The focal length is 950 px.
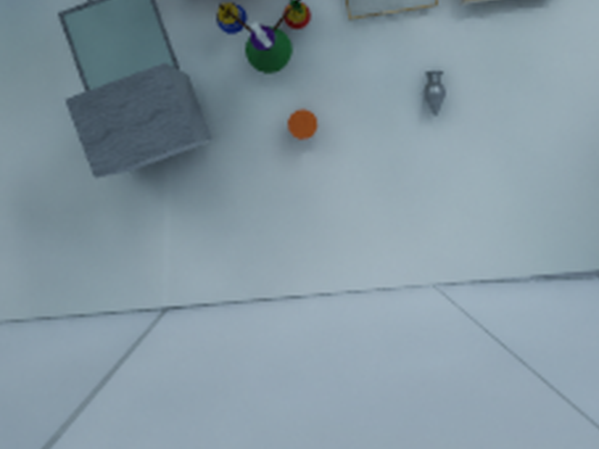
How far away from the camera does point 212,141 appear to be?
4.561 feet

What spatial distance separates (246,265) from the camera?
140.7 cm

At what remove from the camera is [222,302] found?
141.3 cm

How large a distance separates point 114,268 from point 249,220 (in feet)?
0.687

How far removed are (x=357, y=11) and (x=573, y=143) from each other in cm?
37.4

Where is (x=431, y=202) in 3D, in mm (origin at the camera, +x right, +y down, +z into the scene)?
(195, -33, 1394)

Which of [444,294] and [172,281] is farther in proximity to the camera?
[172,281]

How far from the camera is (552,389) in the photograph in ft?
2.745

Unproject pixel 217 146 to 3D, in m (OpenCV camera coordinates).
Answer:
(-0.119, -0.114, 1.391)

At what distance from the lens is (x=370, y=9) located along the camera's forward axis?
1.363 metres

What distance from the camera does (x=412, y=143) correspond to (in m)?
1.386

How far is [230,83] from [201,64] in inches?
1.97

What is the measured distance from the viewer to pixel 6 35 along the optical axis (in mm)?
1380

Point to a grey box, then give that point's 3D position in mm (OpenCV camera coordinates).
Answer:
(157, 106), at (-176, -145, 1173)

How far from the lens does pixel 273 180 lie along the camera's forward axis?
1394 millimetres

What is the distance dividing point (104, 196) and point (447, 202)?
50.4 centimetres
